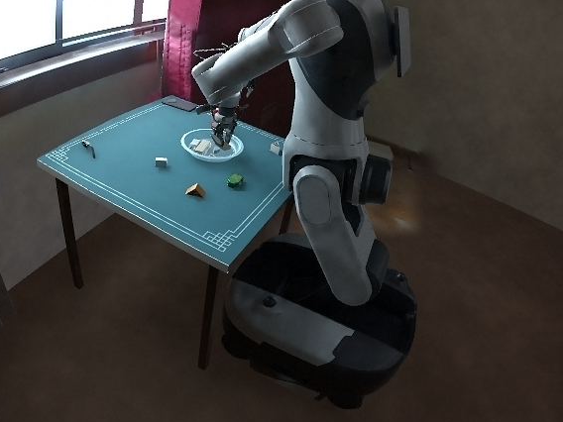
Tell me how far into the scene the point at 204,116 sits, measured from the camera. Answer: 1.67 meters
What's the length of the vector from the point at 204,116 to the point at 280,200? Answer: 0.64 meters
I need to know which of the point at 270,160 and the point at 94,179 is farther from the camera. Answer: the point at 270,160
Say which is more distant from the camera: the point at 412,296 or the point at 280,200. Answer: the point at 412,296
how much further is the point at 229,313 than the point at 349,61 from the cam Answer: 0.45 meters
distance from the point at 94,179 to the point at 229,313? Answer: 0.65 meters
